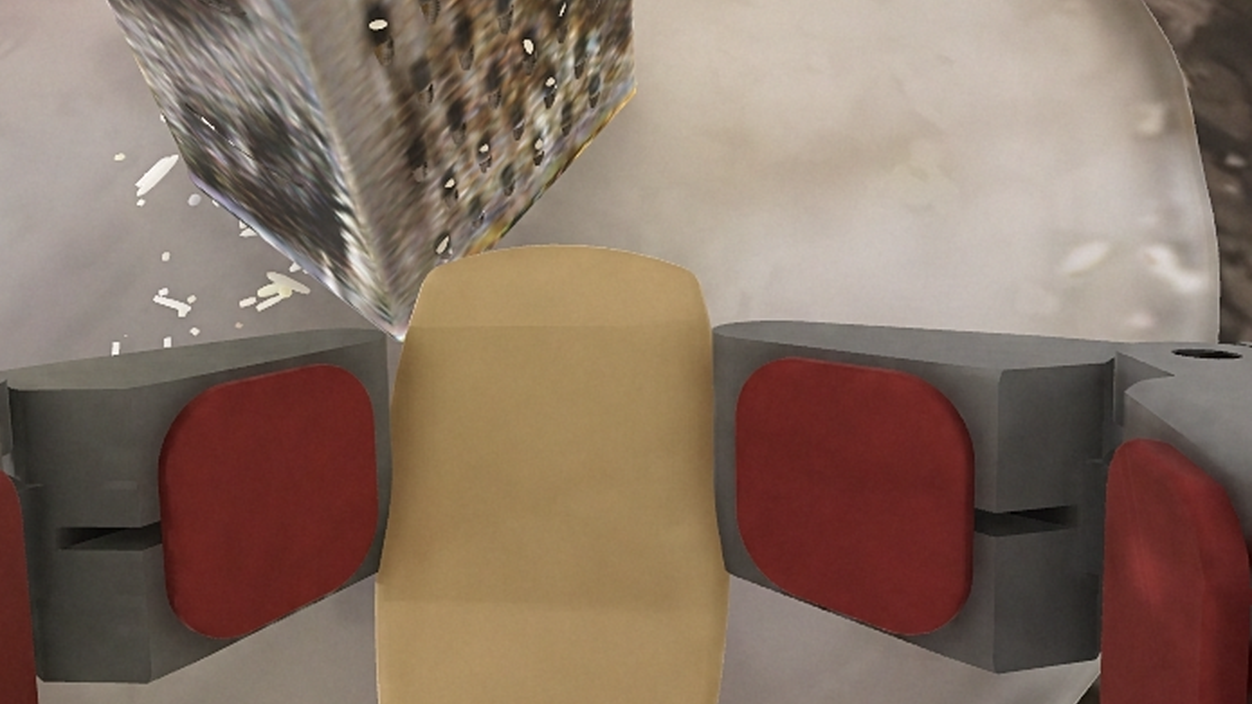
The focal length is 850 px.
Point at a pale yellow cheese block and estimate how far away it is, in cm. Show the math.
Position in the image: (588, 395)
Endpoints: (389, 506), (714, 506)
Span in the image = 714 - 389 = 325 px
Actual span: about 4.8 cm
Distance = focal length * actual span / span in the image = 850 * 4.8 / 325 = 12.6 cm
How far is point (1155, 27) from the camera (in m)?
0.20
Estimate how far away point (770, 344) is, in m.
0.11
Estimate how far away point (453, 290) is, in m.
0.14
